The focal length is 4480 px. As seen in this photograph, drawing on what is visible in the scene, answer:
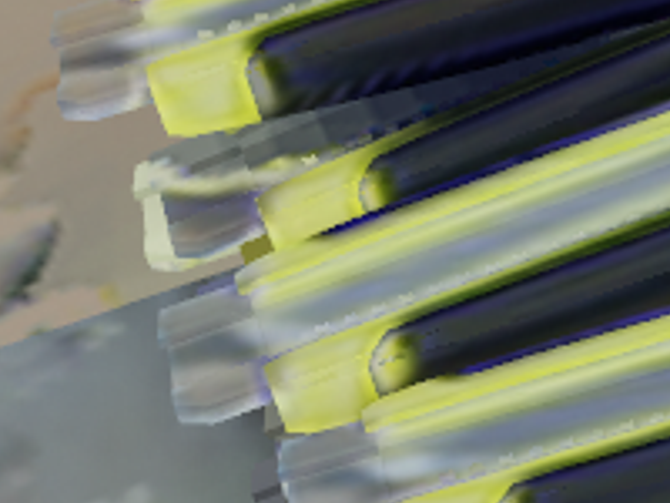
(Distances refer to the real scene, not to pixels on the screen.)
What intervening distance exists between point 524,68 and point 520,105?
1.2cm

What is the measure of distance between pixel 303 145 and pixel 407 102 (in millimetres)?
16

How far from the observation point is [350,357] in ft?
1.940

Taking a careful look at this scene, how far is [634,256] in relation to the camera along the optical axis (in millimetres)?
590

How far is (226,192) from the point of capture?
62.1 centimetres

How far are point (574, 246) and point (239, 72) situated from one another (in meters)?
0.053

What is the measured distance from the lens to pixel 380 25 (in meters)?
0.608

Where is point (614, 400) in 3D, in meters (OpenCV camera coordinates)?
(0.036, 0.019, 0.581)

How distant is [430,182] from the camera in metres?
0.613

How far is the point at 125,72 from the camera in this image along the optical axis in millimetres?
616

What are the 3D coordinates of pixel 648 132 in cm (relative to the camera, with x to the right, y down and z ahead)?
(4.2, -1.6, 60.3)

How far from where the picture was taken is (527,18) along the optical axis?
0.608m

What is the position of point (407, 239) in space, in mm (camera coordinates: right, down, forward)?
(10, -2, 604)

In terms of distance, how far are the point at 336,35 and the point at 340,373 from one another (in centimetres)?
4.9

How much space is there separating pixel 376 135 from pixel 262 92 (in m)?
0.019

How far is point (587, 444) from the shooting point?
571 mm

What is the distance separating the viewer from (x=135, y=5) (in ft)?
2.048
